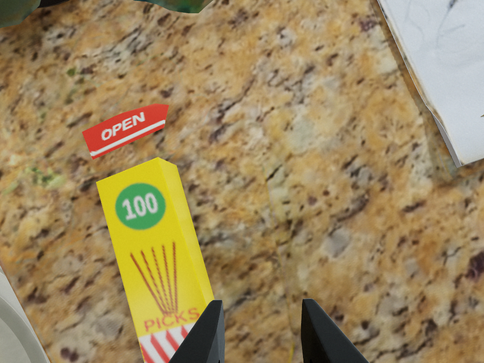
For the tool tip to get to the point at column 452, row 52, move it 0.091 m to the right, 0.058 m up and 0.107 m forward.
The separation between the fingertips and the point at column 480, row 7 measures 0.175 m.
I need to move sideways to line up with the point at column 419, row 77, and the move is 0.076 m to the right.
